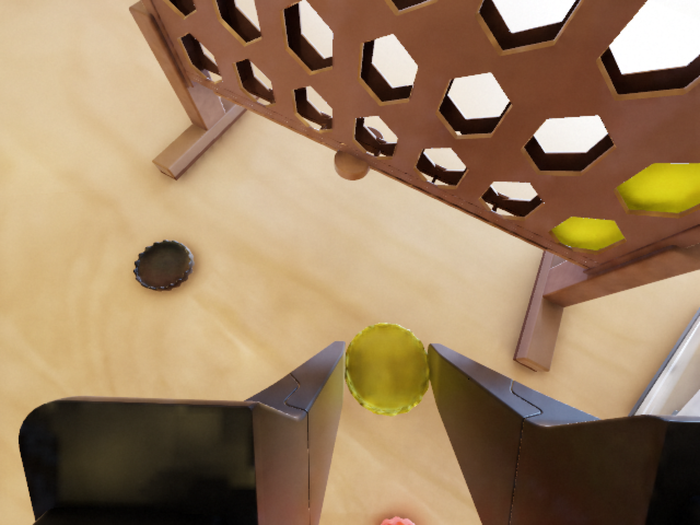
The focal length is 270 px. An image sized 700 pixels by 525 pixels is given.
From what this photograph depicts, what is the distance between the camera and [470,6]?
0.08 metres

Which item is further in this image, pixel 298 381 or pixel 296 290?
pixel 296 290

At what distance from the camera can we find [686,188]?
92 millimetres

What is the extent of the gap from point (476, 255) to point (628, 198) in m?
0.09

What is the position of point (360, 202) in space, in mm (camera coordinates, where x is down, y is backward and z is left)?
(-43, -197, -7)

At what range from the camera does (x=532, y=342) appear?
0.15 m

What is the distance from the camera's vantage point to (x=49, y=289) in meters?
0.16

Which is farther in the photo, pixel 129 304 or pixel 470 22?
pixel 129 304

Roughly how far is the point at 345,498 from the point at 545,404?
0.12 m

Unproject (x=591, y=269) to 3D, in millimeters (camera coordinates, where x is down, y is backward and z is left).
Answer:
(3, -132, -117)

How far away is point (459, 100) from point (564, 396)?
24.0 cm

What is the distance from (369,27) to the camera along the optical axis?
93mm

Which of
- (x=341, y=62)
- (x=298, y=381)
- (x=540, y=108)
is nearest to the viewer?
(x=298, y=381)

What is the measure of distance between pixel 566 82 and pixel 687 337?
0.20 metres

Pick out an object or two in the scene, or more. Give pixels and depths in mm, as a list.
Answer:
- yellow disc (382, 366): 102 mm
- black disc (152, 273): 163 mm
- brown game board (572, 57): 75 mm

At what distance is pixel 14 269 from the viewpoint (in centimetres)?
16.4

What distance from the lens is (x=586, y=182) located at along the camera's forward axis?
10.0 centimetres

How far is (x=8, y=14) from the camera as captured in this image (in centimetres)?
24.9
